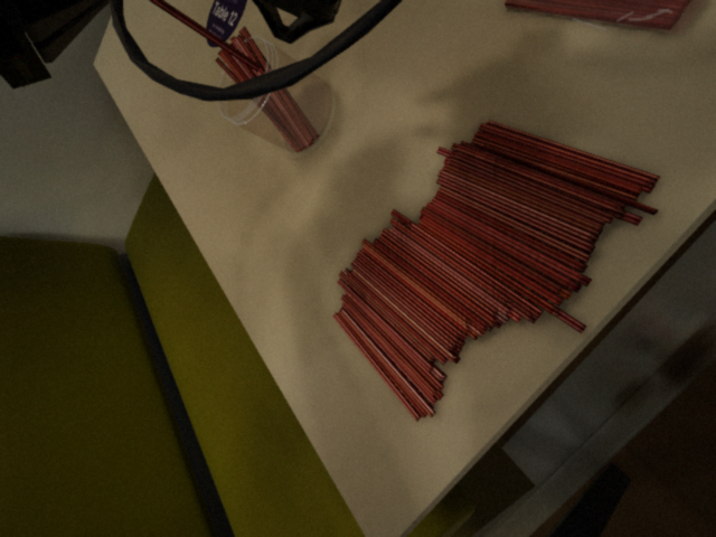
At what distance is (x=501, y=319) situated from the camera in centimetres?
29.5

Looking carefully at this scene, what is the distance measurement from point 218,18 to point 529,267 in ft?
2.223

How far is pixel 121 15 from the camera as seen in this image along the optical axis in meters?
0.188

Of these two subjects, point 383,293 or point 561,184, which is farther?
point 383,293

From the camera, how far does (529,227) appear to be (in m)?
0.293

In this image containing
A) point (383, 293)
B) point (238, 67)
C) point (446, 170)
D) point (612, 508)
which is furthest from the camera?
point (612, 508)

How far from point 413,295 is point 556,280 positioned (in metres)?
0.113

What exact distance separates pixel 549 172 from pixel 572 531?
0.505 m

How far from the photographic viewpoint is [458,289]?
0.318 metres

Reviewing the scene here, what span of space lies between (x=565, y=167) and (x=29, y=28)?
0.344m

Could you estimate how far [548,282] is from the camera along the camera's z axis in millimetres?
274

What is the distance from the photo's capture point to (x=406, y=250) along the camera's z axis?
355 mm

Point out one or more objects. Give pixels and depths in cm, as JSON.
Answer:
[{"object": "red straw", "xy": [256, 66], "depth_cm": 30.7}]

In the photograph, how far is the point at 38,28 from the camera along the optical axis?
24.0 cm

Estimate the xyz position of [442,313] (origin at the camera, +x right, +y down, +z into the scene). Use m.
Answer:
(0.067, 0.036, 0.323)

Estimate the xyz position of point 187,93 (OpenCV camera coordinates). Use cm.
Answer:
(-6.3, -6.5, 15.0)

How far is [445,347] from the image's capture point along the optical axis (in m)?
0.317

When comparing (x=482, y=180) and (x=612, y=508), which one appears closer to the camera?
(x=482, y=180)
